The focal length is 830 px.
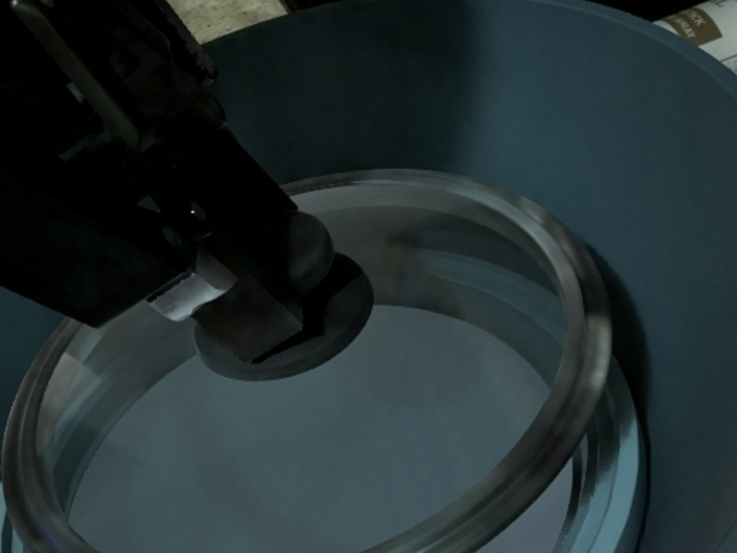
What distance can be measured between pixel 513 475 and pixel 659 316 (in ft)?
0.34

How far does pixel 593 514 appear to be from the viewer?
0.766ft

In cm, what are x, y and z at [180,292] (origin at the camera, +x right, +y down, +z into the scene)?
(-4.4, 0.4, 19.3)

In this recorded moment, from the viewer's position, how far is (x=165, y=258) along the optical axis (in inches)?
6.65

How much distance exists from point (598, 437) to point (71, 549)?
15.6 cm

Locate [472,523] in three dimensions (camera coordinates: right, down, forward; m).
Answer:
(0.024, 0.057, 0.191)

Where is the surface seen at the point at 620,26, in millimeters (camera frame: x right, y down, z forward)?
(80, -80, 269)

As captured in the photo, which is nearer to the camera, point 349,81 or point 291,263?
point 291,263

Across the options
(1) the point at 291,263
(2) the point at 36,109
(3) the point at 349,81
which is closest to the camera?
(2) the point at 36,109

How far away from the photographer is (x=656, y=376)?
0.886ft

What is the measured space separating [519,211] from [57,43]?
157mm

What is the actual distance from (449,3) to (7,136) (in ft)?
0.69

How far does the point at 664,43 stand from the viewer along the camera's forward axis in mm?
254

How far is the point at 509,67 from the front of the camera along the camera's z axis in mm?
316

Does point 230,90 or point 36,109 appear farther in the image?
point 230,90

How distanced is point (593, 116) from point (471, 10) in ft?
0.20

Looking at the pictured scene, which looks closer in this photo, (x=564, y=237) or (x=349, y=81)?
(x=564, y=237)

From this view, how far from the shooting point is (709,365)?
0.800 feet

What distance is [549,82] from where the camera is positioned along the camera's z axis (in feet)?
1.00

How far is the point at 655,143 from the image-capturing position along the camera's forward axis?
0.896ft

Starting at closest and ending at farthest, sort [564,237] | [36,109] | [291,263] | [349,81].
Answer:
[36,109] < [291,263] < [564,237] < [349,81]

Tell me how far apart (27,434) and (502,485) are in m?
0.15

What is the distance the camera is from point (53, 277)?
0.536 feet
